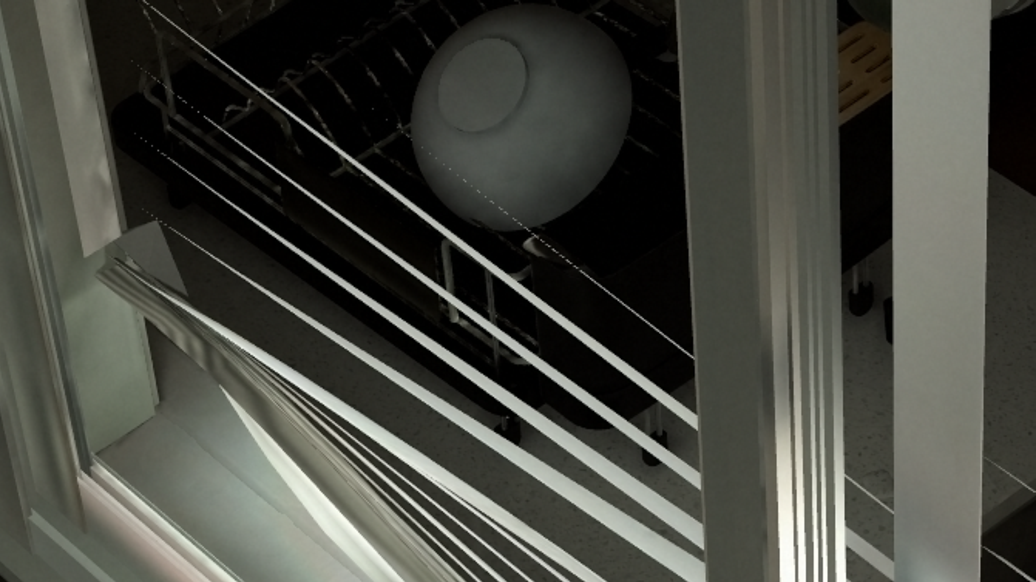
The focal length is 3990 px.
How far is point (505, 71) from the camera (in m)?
2.58
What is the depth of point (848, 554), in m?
2.50
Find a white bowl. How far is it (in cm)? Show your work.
Pixel: (548, 150)
Opposite edges: (437, 197), (603, 30)
Size in pixels = √((603 - 437)² + (197 - 30)²) = 235 px
Physical size ≈ 15.3 cm
Distance from the camera = focal length × physical size / size in pixels = 3990 × 15.3 / 235 = 259.8 cm
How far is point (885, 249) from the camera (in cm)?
269.9
